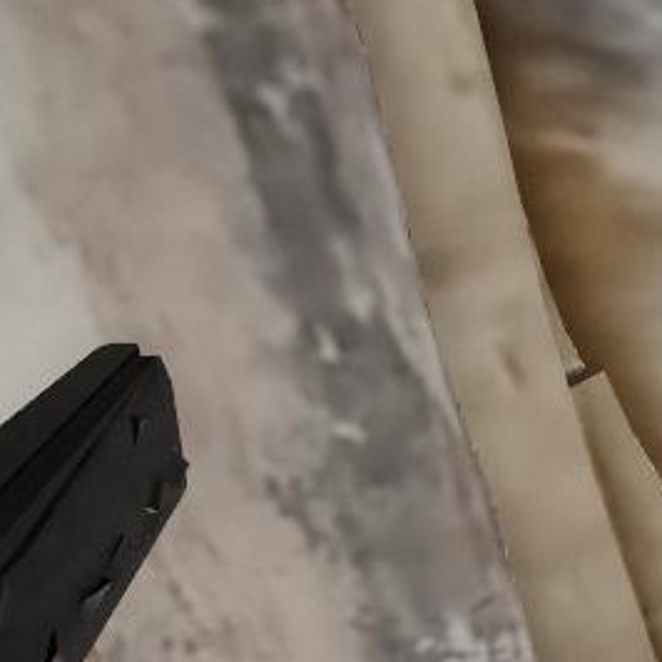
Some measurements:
Operator: Camera-wise, the point at (404, 187) or the point at (536, 618), which is closer?
Robot: the point at (404, 187)
Operator: How far from the camera would you say the point at (289, 503) is? Spell it out.
Robot: one hundred eleven millimetres
Operator: Judging from the image, how far is the point at (207, 386) from the point at (289, 503)? Spell it out.
Robot: twenty millimetres
Operator: Quick one: depth of the point at (543, 424)? Spell it out.
Robot: one hundred four millimetres
Operator: How far does the point at (275, 304) lie from the point of view of this shot? Spell it out.
Robot: one hundred one millimetres
